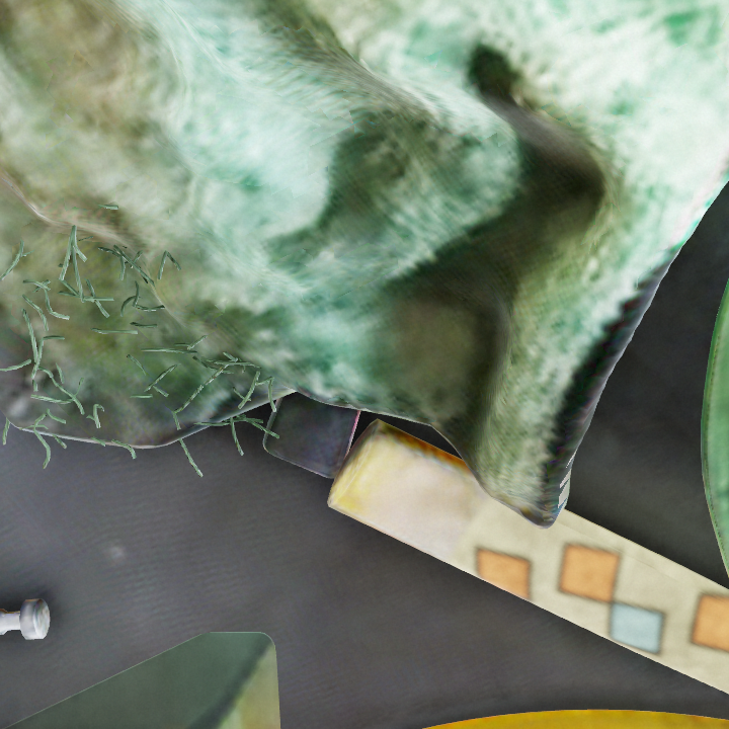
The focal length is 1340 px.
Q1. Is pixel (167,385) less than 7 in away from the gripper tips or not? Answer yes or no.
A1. yes

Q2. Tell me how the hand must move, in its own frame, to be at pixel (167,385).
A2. 1.8 in to the left, 1.1 in down, 4.5 in forward

